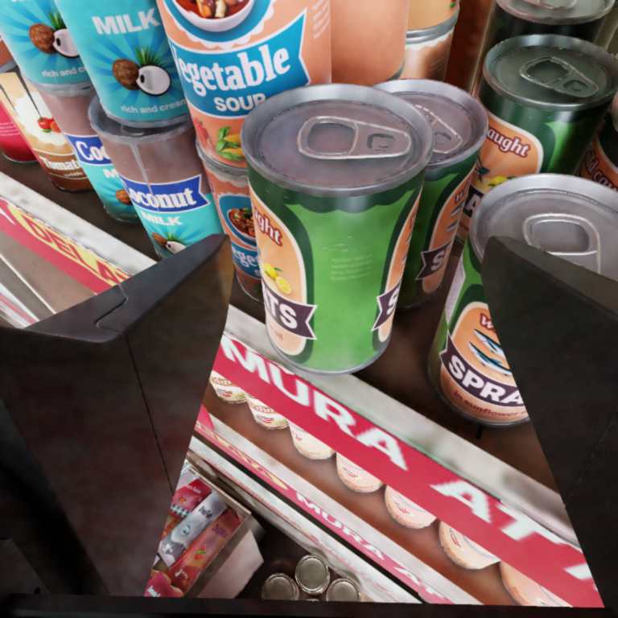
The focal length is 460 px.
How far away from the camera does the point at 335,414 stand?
0.617 ft

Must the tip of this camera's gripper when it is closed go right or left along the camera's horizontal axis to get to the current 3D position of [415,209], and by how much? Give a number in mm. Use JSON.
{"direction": "right", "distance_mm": 20}

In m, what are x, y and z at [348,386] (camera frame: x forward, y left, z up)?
(0.179, -0.015, -0.030)

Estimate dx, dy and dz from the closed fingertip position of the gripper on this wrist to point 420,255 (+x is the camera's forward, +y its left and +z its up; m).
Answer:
(0.085, -0.036, 0.010)

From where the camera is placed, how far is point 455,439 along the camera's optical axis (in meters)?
0.165

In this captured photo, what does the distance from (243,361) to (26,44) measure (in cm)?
15.9

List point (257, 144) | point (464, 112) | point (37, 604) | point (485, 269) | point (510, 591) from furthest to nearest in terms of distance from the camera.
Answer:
point (510, 591) → point (464, 112) → point (257, 144) → point (485, 269) → point (37, 604)

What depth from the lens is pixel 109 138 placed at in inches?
7.32

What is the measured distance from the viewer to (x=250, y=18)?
12.3 centimetres

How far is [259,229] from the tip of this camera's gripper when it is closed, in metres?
0.041

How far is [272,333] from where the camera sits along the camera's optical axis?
18.2 centimetres

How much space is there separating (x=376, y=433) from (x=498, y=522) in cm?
5.3

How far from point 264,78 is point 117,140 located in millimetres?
80

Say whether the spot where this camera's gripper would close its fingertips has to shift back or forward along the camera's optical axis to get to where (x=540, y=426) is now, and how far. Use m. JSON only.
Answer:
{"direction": "back", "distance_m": 0.024}

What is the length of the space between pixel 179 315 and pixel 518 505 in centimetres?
13.3

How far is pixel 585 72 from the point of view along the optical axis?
0.189 m

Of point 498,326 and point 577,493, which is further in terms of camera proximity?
point 498,326

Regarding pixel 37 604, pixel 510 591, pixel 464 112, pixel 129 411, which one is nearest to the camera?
pixel 37 604

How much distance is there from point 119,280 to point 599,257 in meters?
0.208

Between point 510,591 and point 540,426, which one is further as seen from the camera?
point 510,591

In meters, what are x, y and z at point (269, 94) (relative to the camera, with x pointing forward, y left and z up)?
(0.141, 0.012, 0.065)

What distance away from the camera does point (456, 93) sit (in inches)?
7.07

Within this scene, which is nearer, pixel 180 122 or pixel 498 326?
pixel 498 326

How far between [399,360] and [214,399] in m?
0.340

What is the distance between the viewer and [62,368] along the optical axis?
49mm

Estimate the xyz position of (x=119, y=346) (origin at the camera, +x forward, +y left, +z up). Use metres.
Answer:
(0.060, 0.025, -0.005)

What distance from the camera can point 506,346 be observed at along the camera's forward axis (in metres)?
0.097
